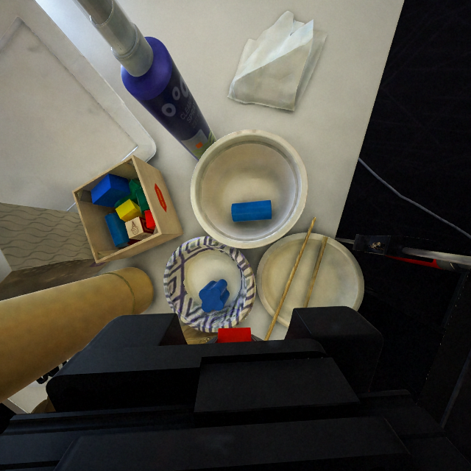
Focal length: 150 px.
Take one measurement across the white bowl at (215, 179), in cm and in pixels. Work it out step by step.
Real span ~ 15.4 cm
Opposite edges: (249, 129), (249, 248)
Span in the image = 248 - 129 = 119 px
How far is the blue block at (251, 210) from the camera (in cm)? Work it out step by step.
Real span ~ 5.9 cm
Opposite edges: (231, 212), (271, 209)
Span in the image = sqrt((271 - 231)**2 + (212 - 209)**2) = 40 px
Distance = focal length * real span / span in the image = 150 * 5.9 / 40 = 22.1 cm
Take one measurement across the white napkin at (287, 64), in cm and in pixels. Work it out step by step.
Real span ~ 12.3 cm
Opposite edges: (243, 48), (311, 73)
Span in the image = sqrt((311 - 243)**2 + (73 - 48)**2) = 72 px
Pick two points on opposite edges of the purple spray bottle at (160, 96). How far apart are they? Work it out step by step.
Real span ~ 4.7 cm
Opposite edges: (147, 110), (181, 76)
Span in the image = sqrt((181 - 147)**2 + (110 - 76)**2) = 48 px
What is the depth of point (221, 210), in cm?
25.2
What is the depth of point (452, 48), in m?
0.782
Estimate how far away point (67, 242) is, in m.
0.244
